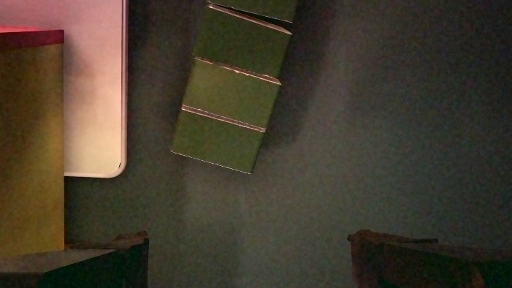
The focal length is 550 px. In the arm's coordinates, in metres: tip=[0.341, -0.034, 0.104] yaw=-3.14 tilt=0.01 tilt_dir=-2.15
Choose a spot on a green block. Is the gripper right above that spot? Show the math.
Green block: at (228, 48)
Spot straight below the gripper: (240, 162)
Offset right in the image ≈ -0.006 m
Offset up in the image ≈ 0.048 m
Image right, in the arm's axes = (cos(yaw), sin(yaw)) = (cos(-3.14), sin(-3.14)) = (-1.000, -0.002)
Image up, in the arm's axes = (-sin(yaw), cos(yaw)) = (0.002, -1.000)
Move = offset right × image right + offset up × image up = -0.006 × (-1.000, -0.002) + 0.048 × (0.002, -1.000) = (0.006, -0.048) m
New position = tip + move = (0.341, -0.034) + (0.006, -0.048) = (0.347, -0.082) m
Distance to move = √(0.006² + (-0.048)²) = 0.048 m
Lined up (within 0.02 m)? 0.048 ≥ 0.02, so no
